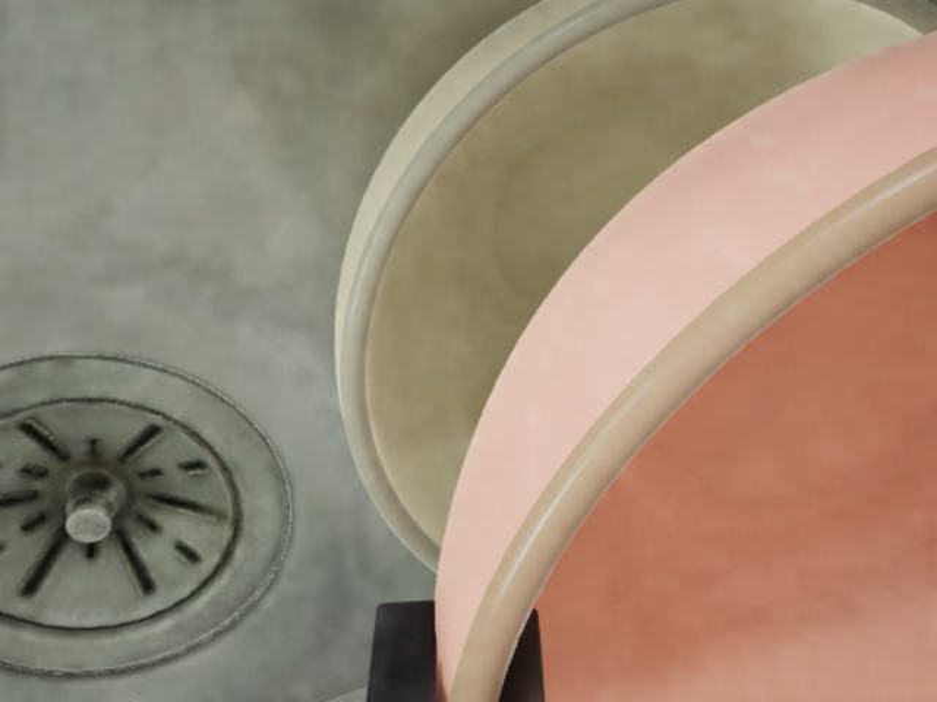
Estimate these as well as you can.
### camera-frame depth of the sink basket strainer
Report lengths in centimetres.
Approximately 31.0 cm

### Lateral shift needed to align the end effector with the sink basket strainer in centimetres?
Left by 10.4 cm

